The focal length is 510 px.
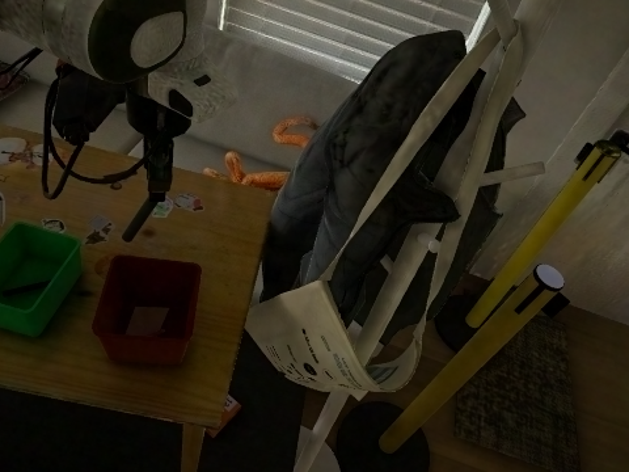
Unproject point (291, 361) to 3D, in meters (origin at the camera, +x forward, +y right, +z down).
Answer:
(0.946, -0.042, 0.232)

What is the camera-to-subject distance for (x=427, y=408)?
142.4 centimetres

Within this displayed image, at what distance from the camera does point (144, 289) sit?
81.2 cm

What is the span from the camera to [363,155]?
2.360 feet

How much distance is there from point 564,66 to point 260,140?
104.4 centimetres

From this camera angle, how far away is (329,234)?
2.659 ft

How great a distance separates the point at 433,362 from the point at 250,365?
903mm

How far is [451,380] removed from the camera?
131.3cm

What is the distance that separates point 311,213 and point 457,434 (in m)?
1.251

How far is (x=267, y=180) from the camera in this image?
1.588m

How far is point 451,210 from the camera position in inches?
27.12

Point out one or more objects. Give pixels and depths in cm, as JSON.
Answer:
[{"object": "red tub", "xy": [108, 324], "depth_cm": 74.1}, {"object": "white coat rack", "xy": [379, 317], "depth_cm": 92.4}, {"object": "barrier post", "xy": [391, 447], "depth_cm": 162.8}, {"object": "green container", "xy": [26, 261], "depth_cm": 82.7}, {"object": "dark grey marker", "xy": [138, 219], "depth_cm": 72.8}, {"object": "white bag", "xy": [319, 362], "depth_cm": 88.3}]

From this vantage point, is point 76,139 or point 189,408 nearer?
point 76,139

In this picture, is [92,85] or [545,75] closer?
[92,85]

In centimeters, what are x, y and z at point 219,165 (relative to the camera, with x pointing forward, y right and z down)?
(185.1, -34.3, -25.3)

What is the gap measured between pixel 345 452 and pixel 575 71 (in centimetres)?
144.7

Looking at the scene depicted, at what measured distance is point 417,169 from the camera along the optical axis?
659 millimetres

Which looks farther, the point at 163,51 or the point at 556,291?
the point at 556,291
